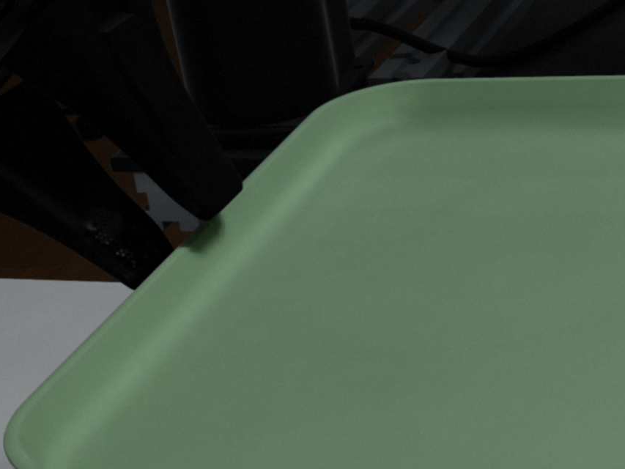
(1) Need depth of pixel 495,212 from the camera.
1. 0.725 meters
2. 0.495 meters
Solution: 2. 0.495 meters
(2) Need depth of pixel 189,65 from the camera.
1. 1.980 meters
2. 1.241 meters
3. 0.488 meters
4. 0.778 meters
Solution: 4. 0.778 meters
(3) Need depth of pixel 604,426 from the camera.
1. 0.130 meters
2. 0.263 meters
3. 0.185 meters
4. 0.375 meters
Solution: 4. 0.375 meters
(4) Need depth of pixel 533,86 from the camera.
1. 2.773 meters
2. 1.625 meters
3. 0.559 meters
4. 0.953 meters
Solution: 3. 0.559 meters
